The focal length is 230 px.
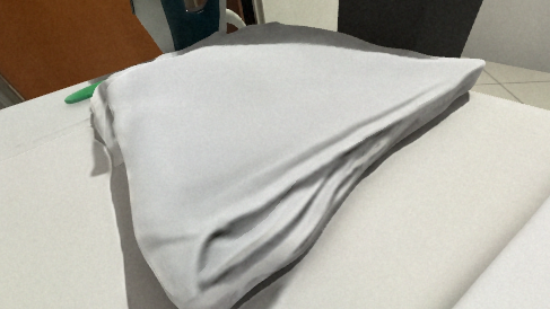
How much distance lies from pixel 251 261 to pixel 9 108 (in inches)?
14.87

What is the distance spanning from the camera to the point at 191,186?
3.79 inches

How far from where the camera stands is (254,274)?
0.273ft

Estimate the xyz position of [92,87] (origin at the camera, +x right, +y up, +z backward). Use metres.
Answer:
(-0.217, 0.079, -0.261)

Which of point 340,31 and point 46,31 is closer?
point 340,31

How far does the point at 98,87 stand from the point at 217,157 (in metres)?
0.16

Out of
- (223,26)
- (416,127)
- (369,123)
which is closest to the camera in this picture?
(369,123)

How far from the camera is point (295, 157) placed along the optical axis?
10.0cm

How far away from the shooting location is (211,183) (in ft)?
0.33

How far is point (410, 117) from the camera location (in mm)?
128

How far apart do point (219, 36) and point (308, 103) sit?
0.22 m

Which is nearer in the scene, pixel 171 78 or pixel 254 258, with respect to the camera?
pixel 254 258

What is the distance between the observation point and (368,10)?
33.0cm

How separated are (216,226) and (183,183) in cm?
3.1

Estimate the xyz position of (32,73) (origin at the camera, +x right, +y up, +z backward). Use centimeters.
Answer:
(-95.0, 31.3, -84.9)

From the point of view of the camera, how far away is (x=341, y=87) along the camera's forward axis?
0.477 ft

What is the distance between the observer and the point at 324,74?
0.527ft
